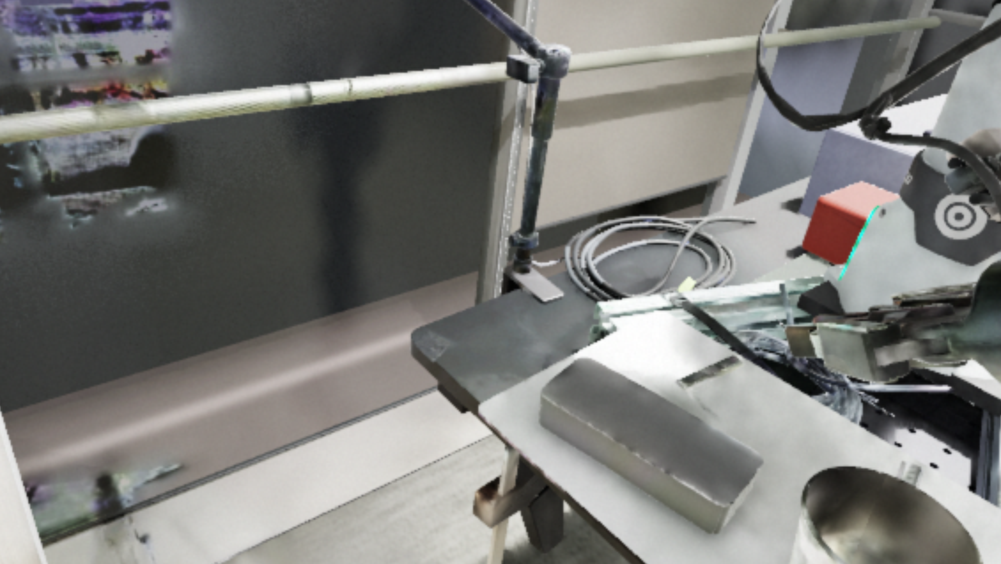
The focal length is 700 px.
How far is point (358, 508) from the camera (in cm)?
155.2
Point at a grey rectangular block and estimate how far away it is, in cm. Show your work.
Pixel: (718, 472)
Edge pixels: (553, 377), (744, 500)
Apparent size = √((744 - 553)² + (500 - 377)²) = 227 px
Actual size ≈ 12.9 cm
Depth = focal length · actual size / apparent size = 700 · 12.9 / 227 = 39.8 cm
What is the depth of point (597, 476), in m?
0.423
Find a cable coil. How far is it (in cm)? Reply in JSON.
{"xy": [633, 224], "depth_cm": 81.9}
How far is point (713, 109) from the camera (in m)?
2.040
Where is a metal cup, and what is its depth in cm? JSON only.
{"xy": [881, 531], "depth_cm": 34.7}
